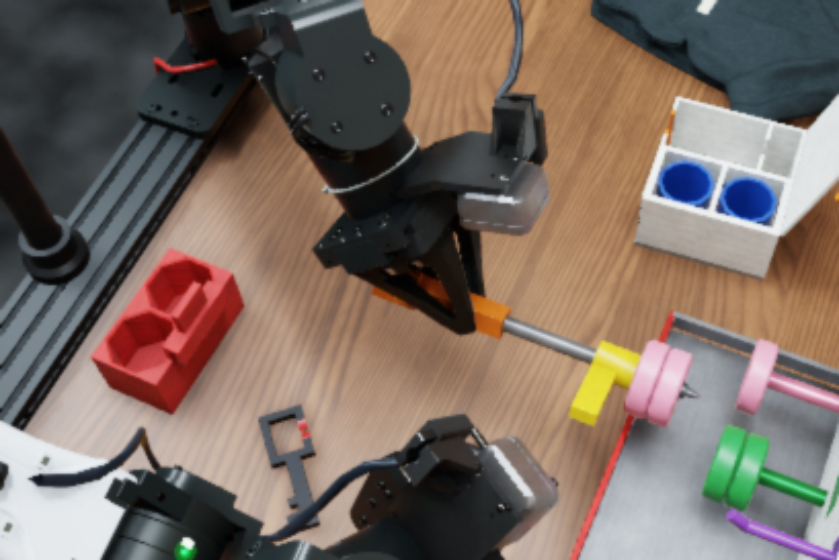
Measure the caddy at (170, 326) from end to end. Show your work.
Physical size ≈ 11.3 cm
Endpoints: (125, 395), (212, 265)
Apparent size = sqrt((212 - 125)^2 + (395 - 265)^2) = 156 px
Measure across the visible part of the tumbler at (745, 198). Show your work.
Physical size ≈ 4.2 cm
Endpoints: (722, 192), (775, 206)
Apparent size = sqrt((775 - 722)^2 + (206 - 192)^2) = 55 px
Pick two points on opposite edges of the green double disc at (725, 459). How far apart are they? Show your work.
Physical size ≈ 4.6 cm
Endpoints: (711, 500), (737, 426)
Apparent size = sqrt((737 - 711)^2 + (500 - 426)^2) = 78 px
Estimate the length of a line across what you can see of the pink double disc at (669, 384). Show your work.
Physical size ≈ 4.6 cm
Endpoints: (655, 424), (682, 351)
Apparent size = sqrt((682 - 655)^2 + (424 - 351)^2) = 78 px
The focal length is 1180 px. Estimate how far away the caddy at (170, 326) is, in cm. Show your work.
Distance from the camera = focal length * physical size / apparent size = 1180 * 11.3 / 156 = 85.5 cm
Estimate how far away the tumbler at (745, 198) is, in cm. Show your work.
Distance from the camera = focal length * physical size / apparent size = 1180 * 4.2 / 55 = 90.1 cm
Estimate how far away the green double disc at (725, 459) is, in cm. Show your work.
Distance from the camera = focal length * physical size / apparent size = 1180 * 4.6 / 78 = 69.6 cm
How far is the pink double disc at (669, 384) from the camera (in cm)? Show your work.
Distance from the camera = focal length * physical size / apparent size = 1180 * 4.6 / 78 = 69.6 cm
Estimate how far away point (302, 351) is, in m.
0.892
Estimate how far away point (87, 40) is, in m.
2.029
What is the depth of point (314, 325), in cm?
90.4
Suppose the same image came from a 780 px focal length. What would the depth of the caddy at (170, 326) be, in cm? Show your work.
Distance from the camera = focal length * physical size / apparent size = 780 * 11.3 / 156 = 56.5 cm
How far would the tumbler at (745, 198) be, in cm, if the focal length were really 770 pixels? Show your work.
Distance from the camera = focal length * physical size / apparent size = 770 * 4.2 / 55 = 58.8 cm
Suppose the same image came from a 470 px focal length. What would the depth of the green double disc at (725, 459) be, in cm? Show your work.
Distance from the camera = focal length * physical size / apparent size = 470 * 4.6 / 78 = 27.7 cm
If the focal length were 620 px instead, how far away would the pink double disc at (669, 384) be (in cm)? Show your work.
Distance from the camera = focal length * physical size / apparent size = 620 * 4.6 / 78 = 36.6 cm
